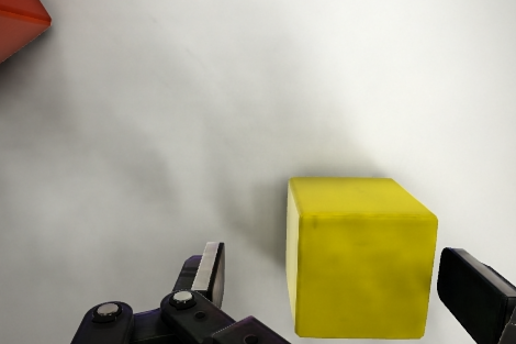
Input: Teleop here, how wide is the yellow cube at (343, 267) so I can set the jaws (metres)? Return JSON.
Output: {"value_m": 0.06}
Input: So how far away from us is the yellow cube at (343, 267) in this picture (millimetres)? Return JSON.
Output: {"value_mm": 138}
